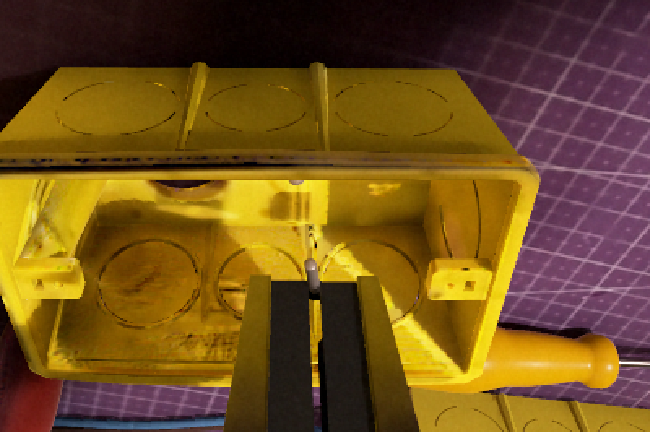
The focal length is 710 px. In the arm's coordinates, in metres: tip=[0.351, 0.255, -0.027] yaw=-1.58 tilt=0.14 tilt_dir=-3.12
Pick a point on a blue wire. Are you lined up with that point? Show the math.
Blue wire: at (179, 421)
Going straight down, the gripper lands at: (307, 178)
Offset right in the image ≈ -0.044 m
Offset up in the image ≈ -0.115 m
Image right, in the arm's axes = (cos(yaw), sin(yaw)) = (cos(-1.58), sin(-1.58)) = (-0.009, -1.000)
Image up, in the arm's axes = (-sin(yaw), cos(yaw)) = (1.000, -0.009)
Move = offset right · image right + offset up · image up = -0.044 · (-0.009, -1.000) + (-0.115) · (1.000, -0.009) = (-0.115, 0.045) m
New position = tip + move = (0.351, 0.255) + (-0.115, 0.045) = (0.236, 0.300) m
Length of the move = √((-0.115)² + 0.045²) = 0.123 m
Lined up (within 0.02 m)? 0.123 ≥ 0.02, so no
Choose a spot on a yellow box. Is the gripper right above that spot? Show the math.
Yellow box: at (46, 208)
Going straight down, the gripper lands at: (307, 178)
Offset right in the image ≈ -0.058 m
Offset up in the image ≈ 0.013 m (measured in the arm's xy plane; from this camera angle, the point appears below the landing spot)
Image right, in the arm's axes = (cos(yaw), sin(yaw)) = (cos(-1.58), sin(-1.58)) = (-0.009, -1.000)
Image up, in the arm's axes = (-sin(yaw), cos(yaw)) = (1.000, -0.009)
Move = offset right · image right + offset up · image up = -0.058 · (-0.009, -1.000) + 0.013 · (1.000, -0.009) = (0.014, 0.058) m
New position = tip + move = (0.351, 0.255) + (0.014, 0.058) = (0.365, 0.313) m
Length of the move = √(0.014² + 0.058²) = 0.060 m
Lined up (within 0.02 m)? 0.060 ≥ 0.02, so no
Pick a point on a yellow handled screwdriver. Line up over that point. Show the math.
Yellow handled screwdriver: at (558, 358)
Going straight down, the gripper lands at: (307, 178)
Offset right in the image ≈ 0.077 m
Offset up in the image ≈ -0.061 m
Image right, in the arm's axes = (cos(yaw), sin(yaw)) = (cos(-1.58), sin(-1.58)) = (-0.009, -1.000)
Image up, in the arm's axes = (-sin(yaw), cos(yaw)) = (1.000, -0.009)
Move = offset right · image right + offset up · image up = 0.077 · (-0.009, -1.000) + (-0.061) · (1.000, -0.009) = (-0.062, -0.076) m
New position = tip + move = (0.351, 0.255) + (-0.062, -0.076) = (0.289, 0.179) m
Length of the move = √((-0.062)² + (-0.076)²) = 0.098 m
Lined up before moving (within 0.02 m)? 0.098 ≥ 0.02, so no
